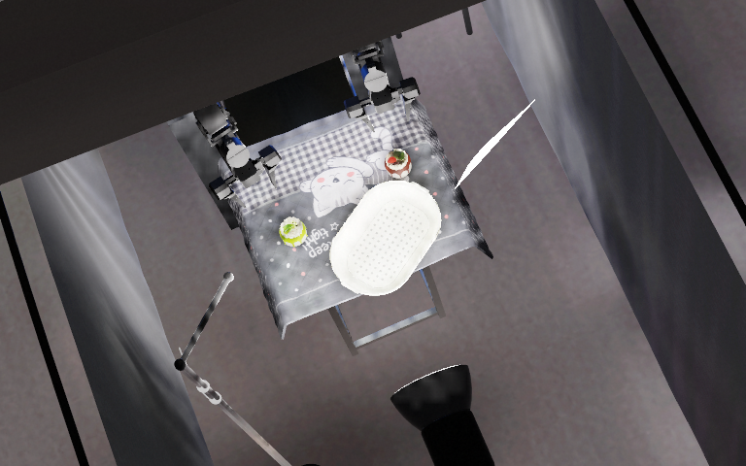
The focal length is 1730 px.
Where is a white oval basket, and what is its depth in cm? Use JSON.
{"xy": [360, 250], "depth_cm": 436.5}
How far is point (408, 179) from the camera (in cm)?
442.8
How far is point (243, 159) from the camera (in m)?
4.120
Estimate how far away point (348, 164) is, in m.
4.468
